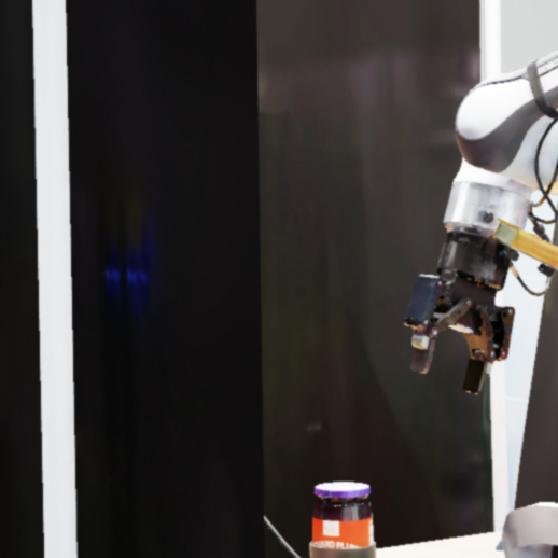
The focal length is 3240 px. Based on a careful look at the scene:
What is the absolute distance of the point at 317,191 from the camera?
4.44 metres

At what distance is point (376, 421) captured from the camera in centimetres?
454.6

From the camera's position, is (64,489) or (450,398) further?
(450,398)

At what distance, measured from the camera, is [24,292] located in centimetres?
317.5

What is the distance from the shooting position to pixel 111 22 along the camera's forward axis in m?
3.04

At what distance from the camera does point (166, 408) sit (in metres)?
3.02

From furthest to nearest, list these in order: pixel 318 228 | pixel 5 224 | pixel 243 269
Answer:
pixel 318 228 → pixel 5 224 → pixel 243 269

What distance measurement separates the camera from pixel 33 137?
10.296 ft

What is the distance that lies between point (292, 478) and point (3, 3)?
1.42 meters

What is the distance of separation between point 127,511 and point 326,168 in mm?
1435

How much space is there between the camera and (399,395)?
14.930 ft

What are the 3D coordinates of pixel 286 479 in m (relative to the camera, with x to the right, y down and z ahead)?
(0.010, 0.275, 4.447)

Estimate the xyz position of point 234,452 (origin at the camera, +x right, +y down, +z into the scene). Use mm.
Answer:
(-41, 160, 2978)

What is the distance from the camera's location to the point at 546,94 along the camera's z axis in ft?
11.06

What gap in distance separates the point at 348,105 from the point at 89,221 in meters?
1.43

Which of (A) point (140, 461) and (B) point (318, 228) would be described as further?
(B) point (318, 228)

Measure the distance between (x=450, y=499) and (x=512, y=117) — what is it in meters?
1.30
